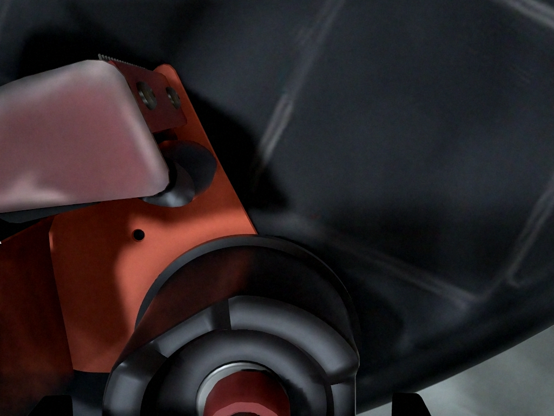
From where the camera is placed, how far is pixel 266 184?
0.194 m

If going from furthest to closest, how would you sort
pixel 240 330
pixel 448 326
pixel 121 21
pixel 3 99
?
1. pixel 448 326
2. pixel 121 21
3. pixel 240 330
4. pixel 3 99

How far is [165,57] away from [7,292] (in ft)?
0.299

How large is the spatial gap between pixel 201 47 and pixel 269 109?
0.031 metres

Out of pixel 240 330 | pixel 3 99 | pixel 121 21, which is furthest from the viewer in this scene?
pixel 121 21

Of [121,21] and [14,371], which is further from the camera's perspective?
[121,21]

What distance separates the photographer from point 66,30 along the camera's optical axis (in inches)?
7.22

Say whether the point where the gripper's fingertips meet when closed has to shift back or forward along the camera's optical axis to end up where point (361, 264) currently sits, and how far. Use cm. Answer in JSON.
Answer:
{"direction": "forward", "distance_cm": 4.0}

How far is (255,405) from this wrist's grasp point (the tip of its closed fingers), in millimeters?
26

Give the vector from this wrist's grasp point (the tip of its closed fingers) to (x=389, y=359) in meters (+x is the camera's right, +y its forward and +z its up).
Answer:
(0.055, 0.048, 0.000)

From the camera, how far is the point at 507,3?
183 mm

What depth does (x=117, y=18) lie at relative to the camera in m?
0.183

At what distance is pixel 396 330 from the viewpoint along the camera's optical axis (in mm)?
205

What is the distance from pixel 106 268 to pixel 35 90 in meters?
0.088

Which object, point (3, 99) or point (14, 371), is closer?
point (3, 99)

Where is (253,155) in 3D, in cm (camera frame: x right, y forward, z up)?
(-0.8, 19.2, 1.9)

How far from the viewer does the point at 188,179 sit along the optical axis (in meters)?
0.132

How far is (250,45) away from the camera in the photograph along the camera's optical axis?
18.5cm

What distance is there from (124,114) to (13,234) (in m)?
0.050

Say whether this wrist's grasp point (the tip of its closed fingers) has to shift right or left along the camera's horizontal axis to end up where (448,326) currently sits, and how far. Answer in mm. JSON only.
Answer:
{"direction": "right", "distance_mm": 78}

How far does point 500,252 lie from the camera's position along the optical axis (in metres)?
0.200

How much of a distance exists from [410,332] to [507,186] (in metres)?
0.065

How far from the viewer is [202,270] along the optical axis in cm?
17.7

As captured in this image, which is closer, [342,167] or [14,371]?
[14,371]

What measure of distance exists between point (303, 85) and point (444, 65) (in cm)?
4.9

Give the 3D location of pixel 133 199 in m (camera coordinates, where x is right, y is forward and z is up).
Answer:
(-0.051, 0.192, 0.003)

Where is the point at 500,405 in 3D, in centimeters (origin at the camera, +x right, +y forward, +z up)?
(40.5, 97.6, -35.8)
